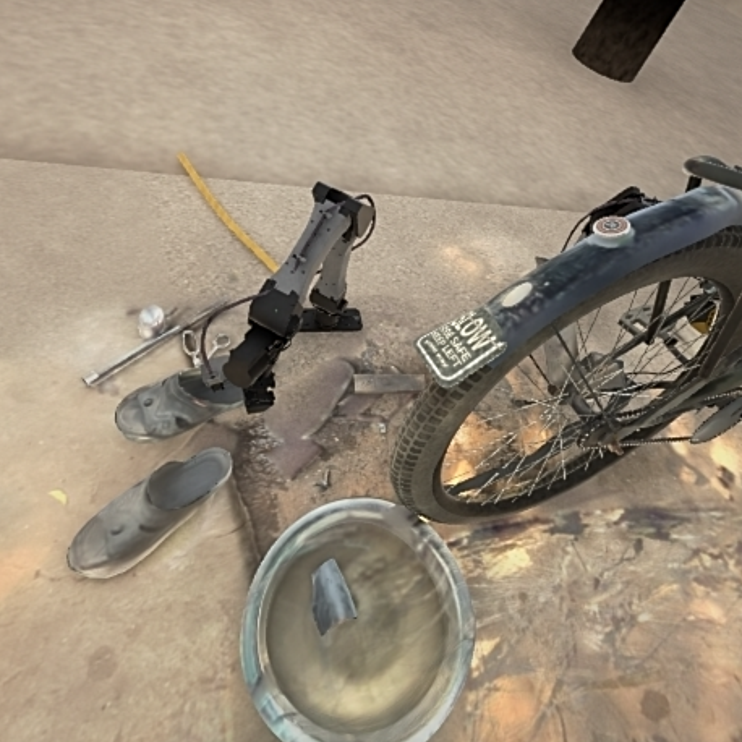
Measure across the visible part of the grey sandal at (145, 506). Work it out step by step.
Actual size ~ 10.7 cm
Edges: (129, 487), (168, 534)
Size in the image = sqrt((168 - 129)**2 + (534 - 487)**2) = 61 px
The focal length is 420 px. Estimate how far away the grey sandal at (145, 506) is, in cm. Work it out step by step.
Distance from the camera = focal length * actual size / size in the image = 420 * 10.7 / 61 = 73.7 cm
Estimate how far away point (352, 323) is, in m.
1.134
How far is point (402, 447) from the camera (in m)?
0.600
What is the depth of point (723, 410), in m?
0.873
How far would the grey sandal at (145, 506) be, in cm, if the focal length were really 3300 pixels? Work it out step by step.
Distance from the camera = focal length * actual size / size in the image = 3300 * 10.7 / 61 = 578.9 cm
